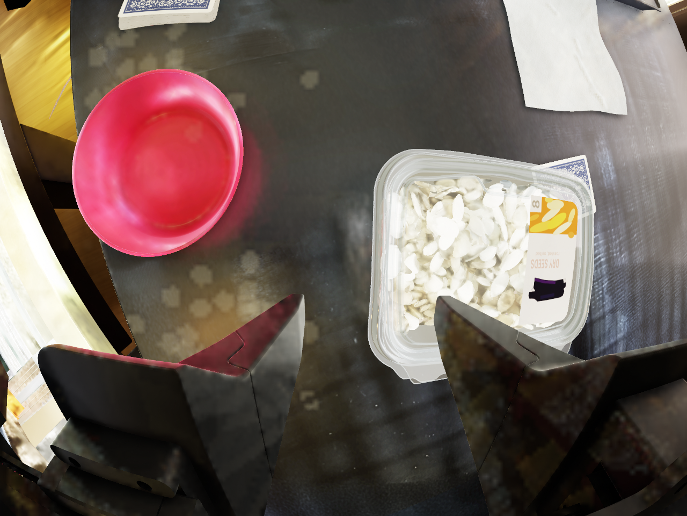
Prompt: Can you see whether point (x=48, y=212) or point (x=259, y=489) is farther from the camera?
Response: Point (x=48, y=212).

Prompt: Can you see whether the white napkin at (x=564, y=72) or the pink bowl at (x=136, y=168) is farther from the camera?
Response: The white napkin.

Prompt: Can you see whether point (x=522, y=345) or point (x=223, y=471) is farther from the camera?
Response: Point (x=522, y=345).

Prompt: Can you see whether point (x=270, y=476) or point (x=12, y=415) is farther from the camera?
Response: Point (x=12, y=415).

Prompt: Report the depth value at point (x=491, y=430).
Response: 6.9 centimeters.

Prompt: The white napkin at (x=564, y=72) and point (x=223, y=471): distance?
Response: 41.3 centimeters.

